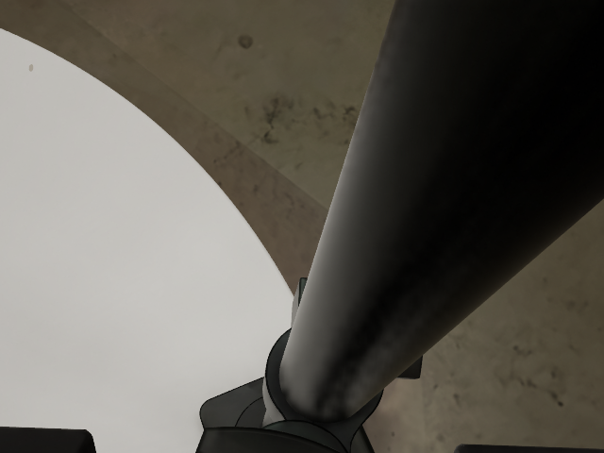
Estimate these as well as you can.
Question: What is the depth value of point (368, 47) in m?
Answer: Along the camera's viewing axis, point (368, 47) is 1.41 m out.

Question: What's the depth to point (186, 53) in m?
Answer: The estimated depth of point (186, 53) from the camera is 1.36 m.

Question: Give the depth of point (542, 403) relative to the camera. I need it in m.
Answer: Relative to the camera, point (542, 403) sits at a depth of 1.10 m.

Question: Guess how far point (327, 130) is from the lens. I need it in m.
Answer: Relative to the camera, point (327, 130) sits at a depth of 1.30 m.

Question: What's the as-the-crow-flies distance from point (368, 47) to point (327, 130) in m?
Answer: The estimated distance from point (327, 130) to point (368, 47) is 0.25 m.

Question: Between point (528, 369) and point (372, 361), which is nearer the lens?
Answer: Of the two, point (372, 361) and point (528, 369), the one nearest the camera is point (372, 361).

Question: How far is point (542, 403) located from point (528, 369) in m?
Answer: Straight-line distance, point (542, 403) to point (528, 369): 0.06 m.

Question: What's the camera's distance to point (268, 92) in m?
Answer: The z-distance from the camera to point (268, 92) is 1.33 m.

